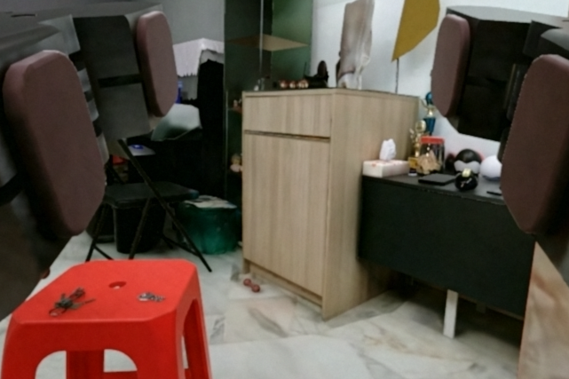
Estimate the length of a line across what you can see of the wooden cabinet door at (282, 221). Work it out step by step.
Actual size ≈ 61.6 cm
Opposite edges: (280, 275), (286, 136)
Apparent size = √((286 - 280)² + (275 - 136)²) = 139 px
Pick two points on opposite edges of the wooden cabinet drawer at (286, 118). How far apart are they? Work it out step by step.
Actual size ≈ 15.3 cm
Opposite edges: (286, 133), (288, 95)
Apparent size = √((288 - 286)² + (133 - 95)²) = 38 px
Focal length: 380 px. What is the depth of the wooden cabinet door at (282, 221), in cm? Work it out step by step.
Depth = focal length × actual size / apparent size = 380 × 61.6 / 139 = 168.4 cm
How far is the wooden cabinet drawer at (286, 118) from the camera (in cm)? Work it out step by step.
Depth = focal length × actual size / apparent size = 380 × 15.3 / 38 = 153.0 cm
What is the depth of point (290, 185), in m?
1.617
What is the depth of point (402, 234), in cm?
144.2
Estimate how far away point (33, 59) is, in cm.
5.8
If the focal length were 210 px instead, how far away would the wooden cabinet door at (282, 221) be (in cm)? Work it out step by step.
Depth = focal length × actual size / apparent size = 210 × 61.6 / 139 = 93.1 cm
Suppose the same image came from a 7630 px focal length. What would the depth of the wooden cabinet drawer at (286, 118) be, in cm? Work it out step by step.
Depth = focal length × actual size / apparent size = 7630 × 15.3 / 38 = 3072.1 cm
